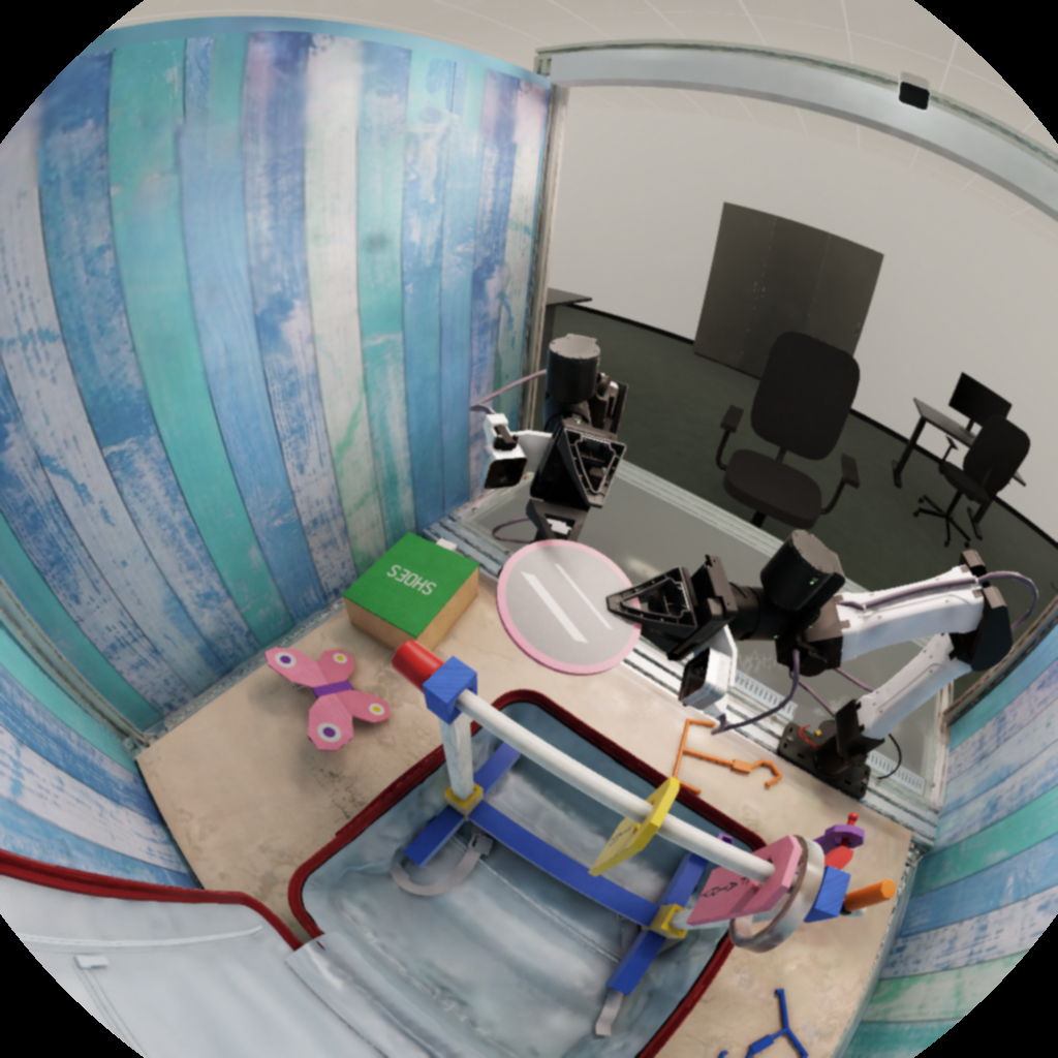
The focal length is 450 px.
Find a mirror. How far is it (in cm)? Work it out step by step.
Location: (571, 611)
Edges: (514, 553), (621, 661)
Apparent span = √((621 - 514)² + (661 - 553)²) = 152 px
Real span ≈ 12.8 cm
Depth = focal length · real span / apparent span = 450 · 12.8 / 152 = 37.9 cm
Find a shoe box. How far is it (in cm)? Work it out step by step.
Location: (422, 580)
Edges: (376, 562), (454, 625)
Apparent span = √((454 - 376)² + (625 - 562)²) = 100 px
Real span ≈ 17.4 cm
Depth = focal length · real span / apparent span = 450 · 17.4 / 100 = 78.3 cm
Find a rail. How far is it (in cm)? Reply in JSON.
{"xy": [602, 786], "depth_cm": 24.7}
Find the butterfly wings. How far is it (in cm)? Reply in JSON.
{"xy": [333, 692], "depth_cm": 59.9}
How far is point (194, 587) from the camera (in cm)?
55.3
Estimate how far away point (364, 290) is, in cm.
56.4
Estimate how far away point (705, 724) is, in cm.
64.6
